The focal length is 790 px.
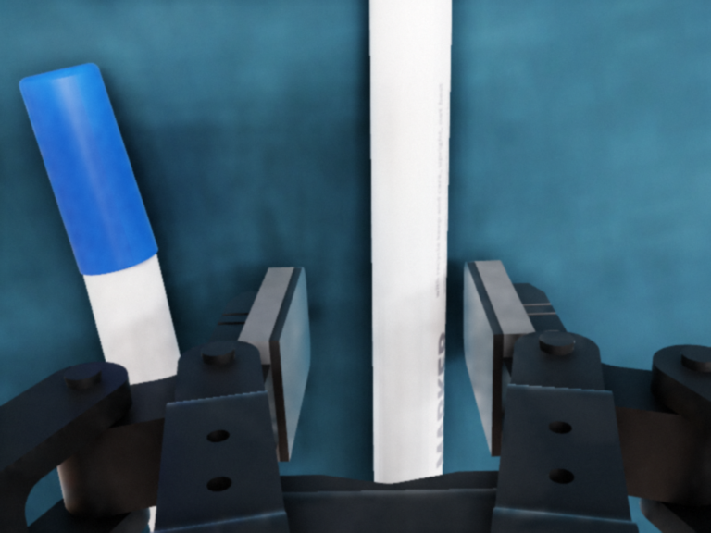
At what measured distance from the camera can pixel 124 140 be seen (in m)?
0.158

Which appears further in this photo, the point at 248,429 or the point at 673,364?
the point at 673,364

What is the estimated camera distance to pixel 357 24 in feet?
0.490

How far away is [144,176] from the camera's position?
0.524 ft

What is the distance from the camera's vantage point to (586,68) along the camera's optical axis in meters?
0.150

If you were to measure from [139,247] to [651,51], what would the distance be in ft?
0.340

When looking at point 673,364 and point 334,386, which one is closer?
point 673,364

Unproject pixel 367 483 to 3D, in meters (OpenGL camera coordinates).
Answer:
(0.001, -0.024, -0.089)

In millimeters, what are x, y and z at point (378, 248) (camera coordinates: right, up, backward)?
(4, 3, -150)

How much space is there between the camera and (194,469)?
81mm

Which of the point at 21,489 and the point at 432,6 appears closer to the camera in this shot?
the point at 21,489

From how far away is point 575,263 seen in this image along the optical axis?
0.162m

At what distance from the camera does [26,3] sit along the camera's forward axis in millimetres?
150

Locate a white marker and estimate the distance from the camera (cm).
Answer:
(414,29), 13.5 cm

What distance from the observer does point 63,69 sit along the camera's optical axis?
140 mm

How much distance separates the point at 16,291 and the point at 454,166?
3.77 inches

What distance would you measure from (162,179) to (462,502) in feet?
0.330

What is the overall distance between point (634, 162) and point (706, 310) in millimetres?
36
